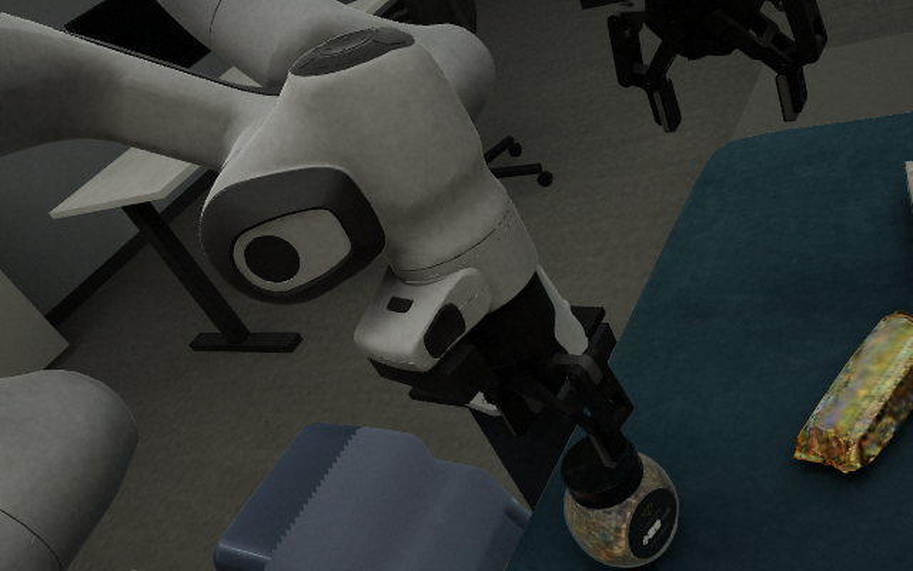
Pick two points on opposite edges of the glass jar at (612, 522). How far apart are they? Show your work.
True size ~ 9.3 cm
Endpoints: (577, 542), (675, 490)
Apparent size = sqrt((675 - 577)**2 + (542 - 490)**2) = 111 px
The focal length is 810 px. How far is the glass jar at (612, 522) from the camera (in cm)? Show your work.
Distance = focal length * true size / apparent size = 810 * 9.3 / 111 = 67.9 cm
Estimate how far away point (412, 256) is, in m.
0.485
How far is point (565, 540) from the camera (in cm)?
74.3
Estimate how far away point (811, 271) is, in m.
0.874
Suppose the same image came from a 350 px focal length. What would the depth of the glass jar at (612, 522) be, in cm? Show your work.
Distance = focal length * true size / apparent size = 350 * 9.3 / 111 = 29.3 cm
